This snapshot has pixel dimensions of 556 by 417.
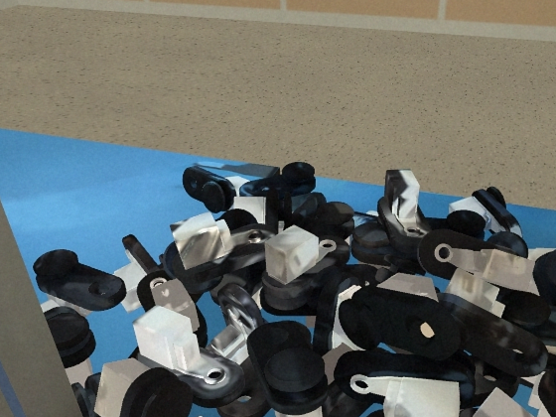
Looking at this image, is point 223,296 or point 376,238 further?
point 376,238

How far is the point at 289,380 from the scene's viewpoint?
19.5 centimetres

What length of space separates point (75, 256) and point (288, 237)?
0.392ft

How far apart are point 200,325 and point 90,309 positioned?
0.056m

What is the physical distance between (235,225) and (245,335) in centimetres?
6.1

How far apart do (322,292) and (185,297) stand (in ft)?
0.217

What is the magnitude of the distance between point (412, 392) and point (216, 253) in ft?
0.372

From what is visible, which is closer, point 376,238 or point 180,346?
point 180,346

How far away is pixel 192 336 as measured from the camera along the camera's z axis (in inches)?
9.11

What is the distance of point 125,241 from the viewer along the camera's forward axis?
0.335 metres

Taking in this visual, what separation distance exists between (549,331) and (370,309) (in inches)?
3.74

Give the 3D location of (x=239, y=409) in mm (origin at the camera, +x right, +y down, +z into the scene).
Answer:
(-15, 79, 223)

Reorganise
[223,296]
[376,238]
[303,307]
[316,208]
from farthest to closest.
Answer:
[316,208]
[376,238]
[303,307]
[223,296]

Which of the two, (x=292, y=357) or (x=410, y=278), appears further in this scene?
(x=410, y=278)

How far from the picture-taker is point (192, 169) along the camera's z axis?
0.411 metres

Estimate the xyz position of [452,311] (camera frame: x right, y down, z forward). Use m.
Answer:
(0.070, 0.041, 0.224)

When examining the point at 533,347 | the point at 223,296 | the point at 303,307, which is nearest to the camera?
the point at 533,347

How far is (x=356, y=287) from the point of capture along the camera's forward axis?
25.1 centimetres

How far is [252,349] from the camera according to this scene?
226 mm

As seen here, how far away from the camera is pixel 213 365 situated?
0.234 m

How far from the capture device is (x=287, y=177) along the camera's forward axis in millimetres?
376

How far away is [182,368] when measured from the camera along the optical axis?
0.762 feet

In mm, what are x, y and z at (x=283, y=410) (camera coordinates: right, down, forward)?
(2, 71, 199)
